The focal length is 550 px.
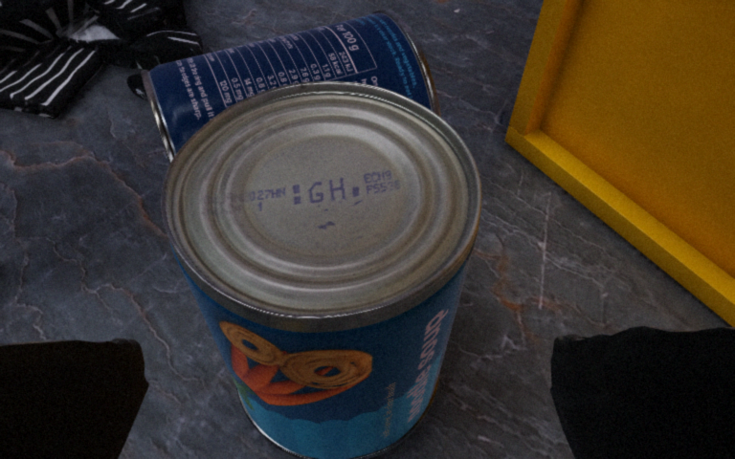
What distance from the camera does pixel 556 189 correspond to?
296 mm

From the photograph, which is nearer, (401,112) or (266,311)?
(266,311)

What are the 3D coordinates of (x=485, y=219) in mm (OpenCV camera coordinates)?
(61, -5, 283)

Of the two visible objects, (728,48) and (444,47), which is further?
(444,47)

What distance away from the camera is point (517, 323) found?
0.25 m

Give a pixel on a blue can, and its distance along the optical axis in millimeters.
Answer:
(279, 201), 148 millimeters

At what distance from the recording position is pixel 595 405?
9.6cm

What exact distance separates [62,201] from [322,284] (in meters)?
0.22

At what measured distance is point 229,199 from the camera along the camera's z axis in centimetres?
14.6

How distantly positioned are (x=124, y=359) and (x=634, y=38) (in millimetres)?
229

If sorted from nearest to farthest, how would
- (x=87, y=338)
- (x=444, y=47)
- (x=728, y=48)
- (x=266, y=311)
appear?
(x=266, y=311)
(x=728, y=48)
(x=87, y=338)
(x=444, y=47)

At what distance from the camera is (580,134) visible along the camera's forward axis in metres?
0.28

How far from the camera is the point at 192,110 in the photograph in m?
0.21

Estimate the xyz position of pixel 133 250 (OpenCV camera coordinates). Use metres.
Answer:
(-0.115, 0.010, 0.269)

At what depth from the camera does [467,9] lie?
1.327 ft

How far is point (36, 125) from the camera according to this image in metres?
0.32

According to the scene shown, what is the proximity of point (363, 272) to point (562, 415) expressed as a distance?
2.10 inches
